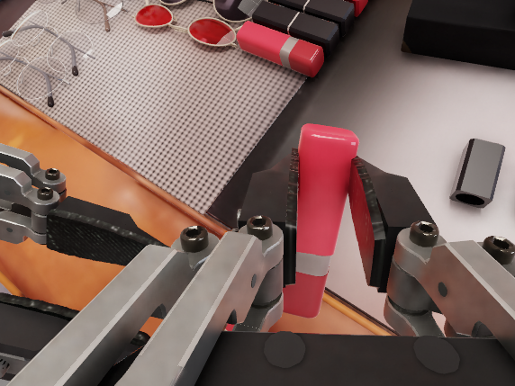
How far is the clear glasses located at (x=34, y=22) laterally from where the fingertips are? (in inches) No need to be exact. 12 in left
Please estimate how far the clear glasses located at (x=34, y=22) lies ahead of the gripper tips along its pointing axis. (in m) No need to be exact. Approx. 0.27 m
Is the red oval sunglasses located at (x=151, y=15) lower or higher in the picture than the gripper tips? Higher
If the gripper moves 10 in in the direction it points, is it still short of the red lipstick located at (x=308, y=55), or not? No
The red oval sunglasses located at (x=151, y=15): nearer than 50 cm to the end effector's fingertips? Yes
